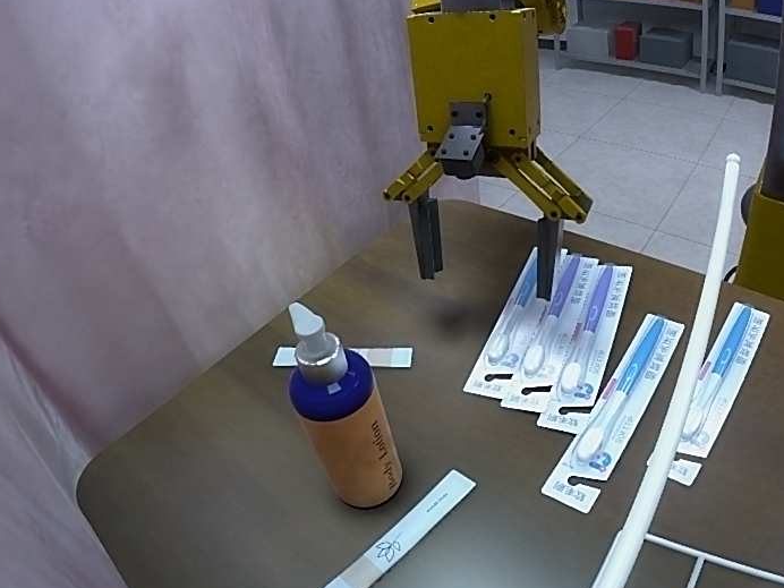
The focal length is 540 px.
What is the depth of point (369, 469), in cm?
35.3
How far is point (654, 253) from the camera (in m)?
1.686
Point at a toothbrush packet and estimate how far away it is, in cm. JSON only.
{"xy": [602, 321], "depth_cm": 49.6}
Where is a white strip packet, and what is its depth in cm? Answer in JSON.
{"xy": [443, 496], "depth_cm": 38.1}
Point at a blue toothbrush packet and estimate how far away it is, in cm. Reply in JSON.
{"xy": [518, 321], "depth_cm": 51.0}
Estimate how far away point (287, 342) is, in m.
0.562
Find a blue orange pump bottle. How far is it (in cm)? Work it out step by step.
Location: (363, 452)
Edge pixels: (311, 446), (386, 418)
Apparent size = sqrt((386 - 311)^2 + (446 - 418)^2) = 80 px
Physical size: about 5.4 cm
Distance = focal length * physical size / apparent size = 540 * 5.4 / 80 = 36.5 cm
